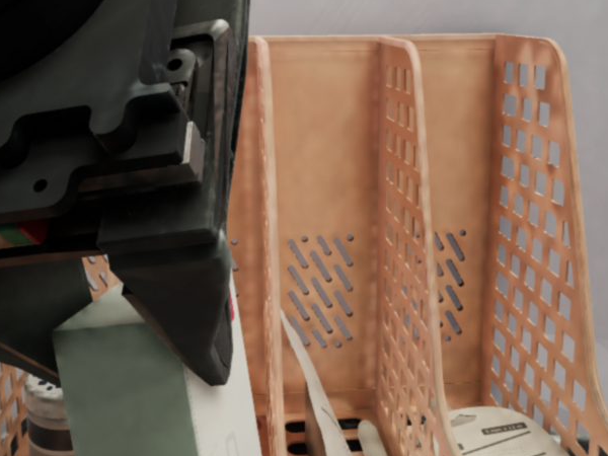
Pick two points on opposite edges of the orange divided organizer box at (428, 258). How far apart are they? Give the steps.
True span ≈ 22.3 cm
Edge pixels: (234, 261), (586, 257)
Span in the image = sqrt((586 - 234)^2 + (261 - 257)^2) = 352 px
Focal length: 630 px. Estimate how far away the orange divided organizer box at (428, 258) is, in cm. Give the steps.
Distance = focal length * true span / span in the image = 630 * 22.3 / 352 = 39.9 cm
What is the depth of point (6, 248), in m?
0.114
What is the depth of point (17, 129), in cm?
10.4
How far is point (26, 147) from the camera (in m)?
0.106
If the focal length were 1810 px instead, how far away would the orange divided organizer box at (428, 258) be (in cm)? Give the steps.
Distance = focal length * true span / span in the image = 1810 * 22.3 / 352 = 114.7 cm
